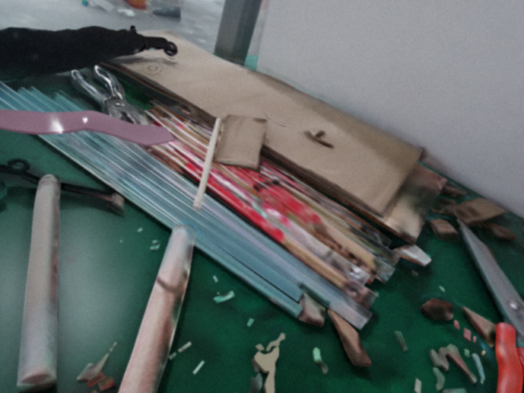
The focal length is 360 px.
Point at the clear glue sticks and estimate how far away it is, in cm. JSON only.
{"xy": [250, 231], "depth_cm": 23.7}
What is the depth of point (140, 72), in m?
0.376
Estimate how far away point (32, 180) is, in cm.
22.2
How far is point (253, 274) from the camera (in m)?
0.209
